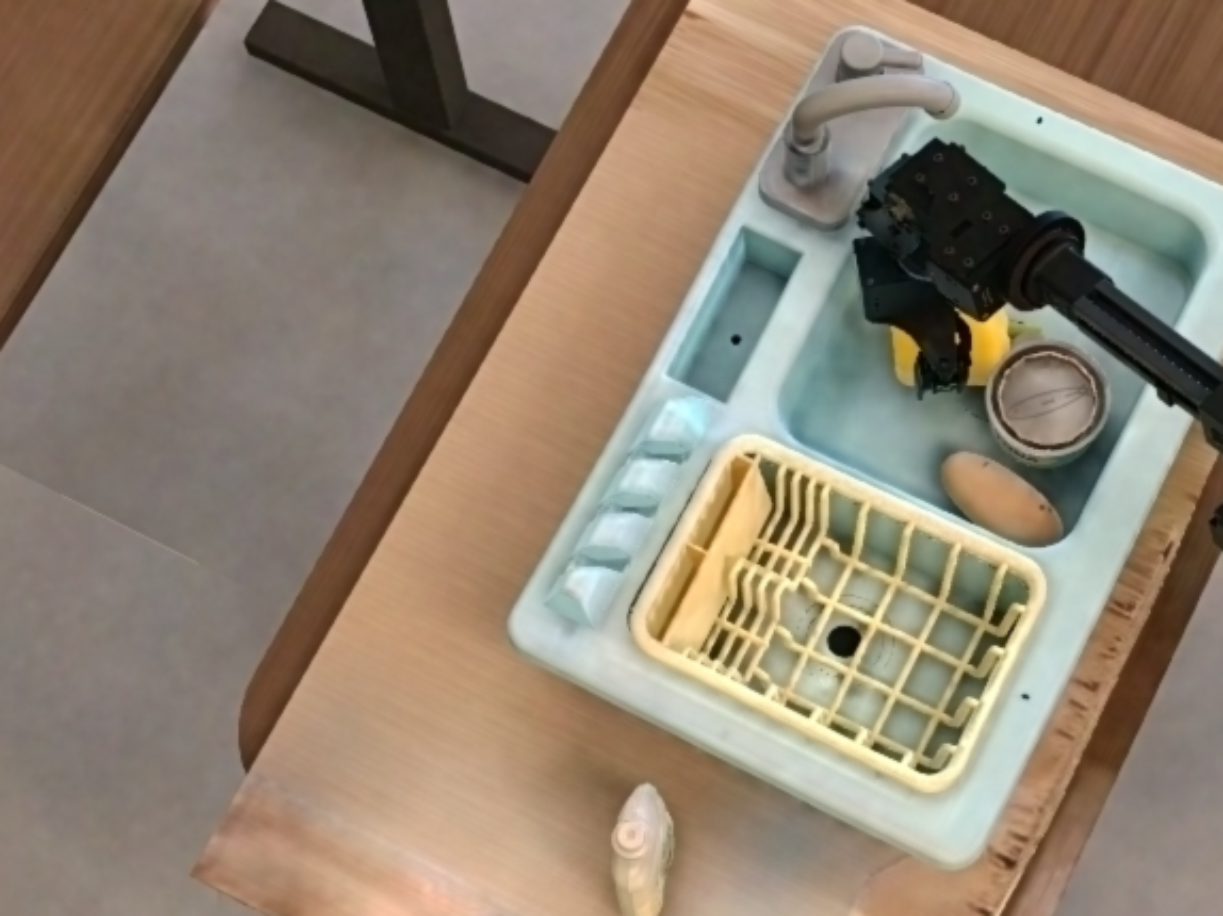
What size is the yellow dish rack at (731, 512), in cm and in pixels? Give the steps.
True size ≈ 18.3 cm
Opposite edges: (674, 530), (1001, 687)
Size in pixels = √((1001 − 674)² + (687 − 530)²) = 363 px
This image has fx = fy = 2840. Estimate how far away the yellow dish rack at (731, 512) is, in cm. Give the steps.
Depth = focal length × true size ÷ size in pixels = 2840 × 18.3 ÷ 363 = 143.2 cm
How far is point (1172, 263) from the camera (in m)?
1.544
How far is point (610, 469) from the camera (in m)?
1.455
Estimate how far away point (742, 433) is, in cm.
146.1
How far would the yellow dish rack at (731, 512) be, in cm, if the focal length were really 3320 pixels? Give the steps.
Depth = focal length × true size ÷ size in pixels = 3320 × 18.3 ÷ 363 = 167.4 cm
